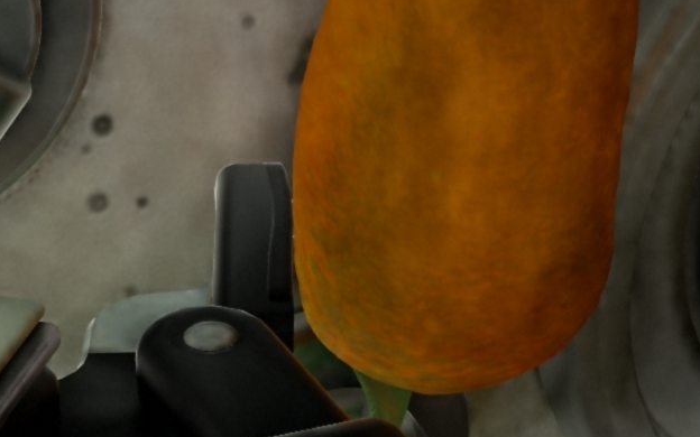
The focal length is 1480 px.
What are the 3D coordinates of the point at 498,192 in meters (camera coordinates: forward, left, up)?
(0.160, -0.016, 0.003)

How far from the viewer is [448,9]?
152mm

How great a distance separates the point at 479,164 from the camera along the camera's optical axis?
159 mm

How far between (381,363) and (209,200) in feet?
0.11

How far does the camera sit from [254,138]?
0.19 meters

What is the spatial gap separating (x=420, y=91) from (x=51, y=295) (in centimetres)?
6.0

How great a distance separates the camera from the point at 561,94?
15.8 centimetres

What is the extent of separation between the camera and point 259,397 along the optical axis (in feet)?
0.37

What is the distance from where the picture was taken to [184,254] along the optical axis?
0.641ft

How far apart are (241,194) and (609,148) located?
0.143ft

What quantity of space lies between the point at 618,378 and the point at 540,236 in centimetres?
7.2

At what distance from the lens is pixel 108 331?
133mm

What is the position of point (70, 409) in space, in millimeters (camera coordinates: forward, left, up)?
(120, 23, -16)

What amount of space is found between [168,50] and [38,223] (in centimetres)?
2.7

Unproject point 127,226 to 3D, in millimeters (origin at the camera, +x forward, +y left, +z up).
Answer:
(190, 29, -1)

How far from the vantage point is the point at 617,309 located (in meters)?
0.22

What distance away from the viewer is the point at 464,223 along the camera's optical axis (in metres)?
0.16
